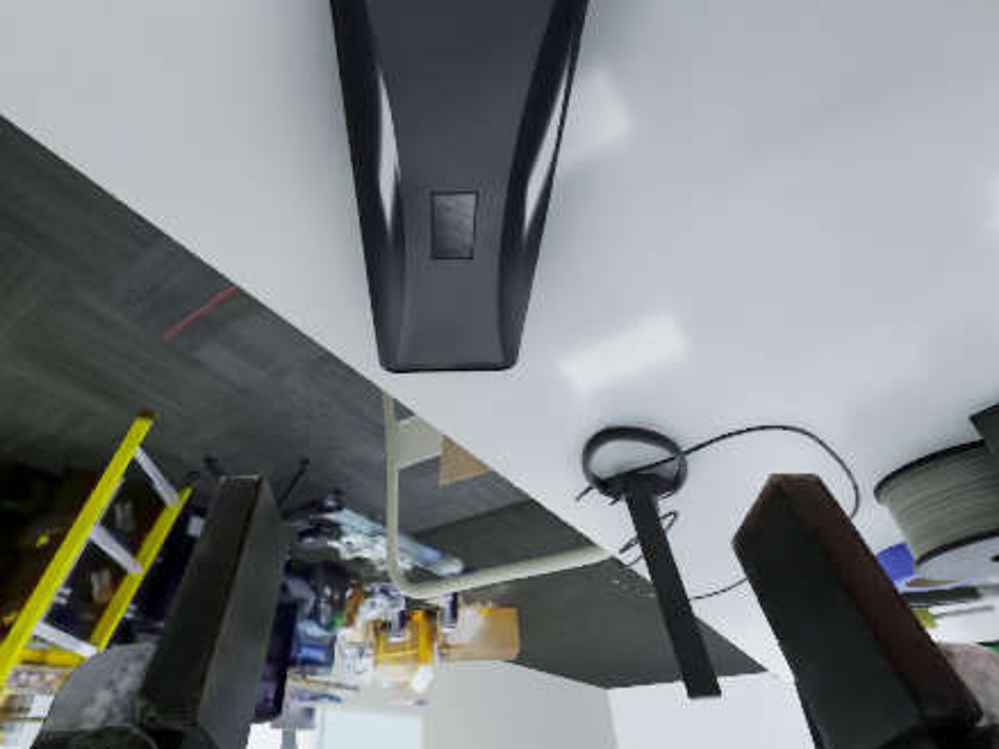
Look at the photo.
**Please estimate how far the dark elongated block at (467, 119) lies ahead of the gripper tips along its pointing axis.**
54mm

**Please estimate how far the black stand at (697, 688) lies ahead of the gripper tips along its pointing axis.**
17mm

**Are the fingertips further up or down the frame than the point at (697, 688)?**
Up

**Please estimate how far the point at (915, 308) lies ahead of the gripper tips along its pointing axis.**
105mm

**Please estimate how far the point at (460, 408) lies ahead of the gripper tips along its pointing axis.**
115mm

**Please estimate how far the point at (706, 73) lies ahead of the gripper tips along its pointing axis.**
83mm

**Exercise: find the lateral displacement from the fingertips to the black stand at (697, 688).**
Right 96mm

